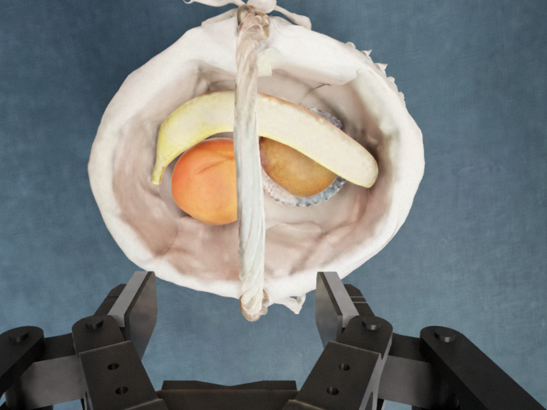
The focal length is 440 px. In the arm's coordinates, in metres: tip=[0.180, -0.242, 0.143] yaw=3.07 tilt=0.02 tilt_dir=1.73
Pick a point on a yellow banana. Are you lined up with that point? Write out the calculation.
Yellow banana: pixel (342, 149)
Going straight down, the gripper lands at: (237, 245)
Error right in the image ≈ 0.076 m
Error up in the image ≈ 0.033 m
Image right, in the arm's axes = (cos(yaw), sin(yaw)) = (cos(3.07), sin(3.07)) = (-0.997, 0.072)
Image up, in the arm's axes = (-sin(yaw), cos(yaw)) = (-0.072, -0.997)
Move = error right * image right + error up * image up = 0.076 * (-0.997, 0.072) + 0.033 * (-0.072, -0.997) = (-0.078, -0.027) m
Target = tip + move = (0.180, -0.242) + (-0.078, -0.027) = (0.102, -0.269) m
Distance to move = sqrt((-0.078)^2 + (-0.027)^2) = 0.083 m
Lined up (within 0.02 m)? 0.083 >= 0.02, so no
